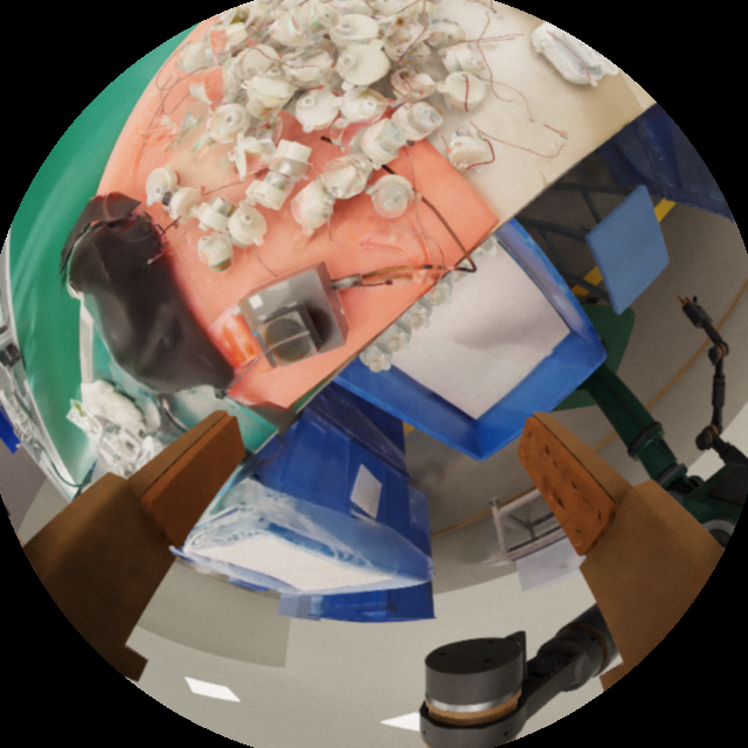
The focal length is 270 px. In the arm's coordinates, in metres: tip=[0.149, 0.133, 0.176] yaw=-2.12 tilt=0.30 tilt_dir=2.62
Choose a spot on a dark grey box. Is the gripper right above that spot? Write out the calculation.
Dark grey box: at (284, 299)
Going straight down, the gripper lands at: (380, 263)
Error right in the picture ≈ -0.077 m
Error up in the picture ≈ -0.016 m
Picture right, in the arm's axes = (cos(yaw), sin(yaw)) = (cos(-2.12), sin(-2.12)) = (-0.522, -0.853)
Picture up, in the arm's axes = (-sin(yaw), cos(yaw)) = (0.853, -0.522)
Move = error right · picture right + error up · picture up = -0.077 · (-0.522, -0.853) + (-0.016) · (0.853, -0.522) = (0.027, 0.074) m
Goal = tip + move = (0.149, 0.133) + (0.027, 0.074) = (0.176, 0.207) m
Distance to move = √(0.027² + 0.074²) = 0.079 m
Lined up (within 0.02 m)? 0.079 ≥ 0.02, so no
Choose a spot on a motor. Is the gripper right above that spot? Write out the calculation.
Motor: at (470, 149)
Going straight down, the gripper lands at: (380, 263)
Error right in the picture ≈ 0.066 m
Error up in the picture ≈ 0.099 m
Picture right, in the arm's axes = (cos(yaw), sin(yaw)) = (cos(-2.12), sin(-2.12)) = (-0.522, -0.853)
Picture up, in the arm's axes = (-sin(yaw), cos(yaw)) = (0.853, -0.522)
Move = error right · picture right + error up · picture up = 0.066 · (-0.522, -0.853) + 0.099 · (0.853, -0.522) = (0.050, -0.108) m
Goal = tip + move = (0.149, 0.133) + (0.050, -0.108) = (0.199, 0.025) m
Distance to move = √(0.050² + (-0.108)²) = 0.119 m
Lined up (within 0.02 m)? 0.119 ≥ 0.02, so no
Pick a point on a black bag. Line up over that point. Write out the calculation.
Black bag: at (165, 354)
Going straight down, the gripper lands at: (380, 263)
Error right in the picture ≈ -0.215 m
Error up in the picture ≈ -0.053 m
Picture right, in the arm's axes = (cos(yaw), sin(yaw)) = (cos(-2.12), sin(-2.12)) = (-0.522, -0.853)
Picture up, in the arm's axes = (-sin(yaw), cos(yaw)) = (0.853, -0.522)
Move = error right · picture right + error up · picture up = -0.215 · (-0.522, -0.853) + (-0.053) · (0.853, -0.522) = (0.067, 0.211) m
Goal = tip + move = (0.149, 0.133) + (0.067, 0.211) = (0.216, 0.344) m
Distance to move = √(0.067² + 0.211²) = 0.221 m
Lined up already (within 0.02 m)? 0.221 ≥ 0.02, so no
